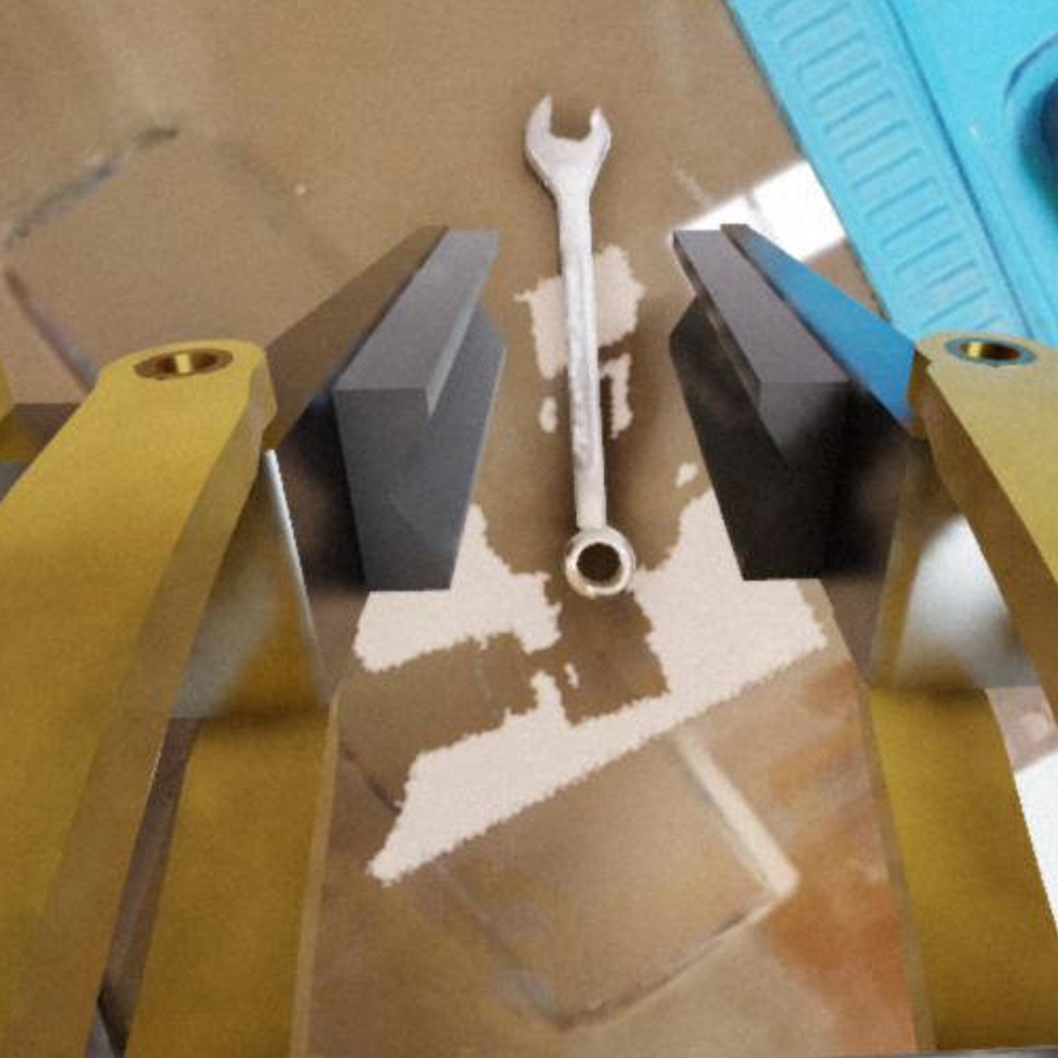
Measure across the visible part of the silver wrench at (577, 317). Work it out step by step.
Physical size ≈ 9.3 cm
Edges: (567, 139), (595, 599)
Size in the image = sqrt((595 - 567)^2 + (599 - 139)^2) = 461 px
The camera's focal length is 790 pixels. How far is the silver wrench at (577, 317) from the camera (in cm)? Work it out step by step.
Distance = focal length * physical size / size in the image = 790 * 9.3 / 461 = 15.9 cm
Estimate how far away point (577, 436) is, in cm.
16.3
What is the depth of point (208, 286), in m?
0.161
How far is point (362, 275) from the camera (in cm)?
9.4
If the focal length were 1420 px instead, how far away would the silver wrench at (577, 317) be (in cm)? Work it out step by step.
Distance = focal length * physical size / size in the image = 1420 * 9.3 / 461 = 28.6 cm
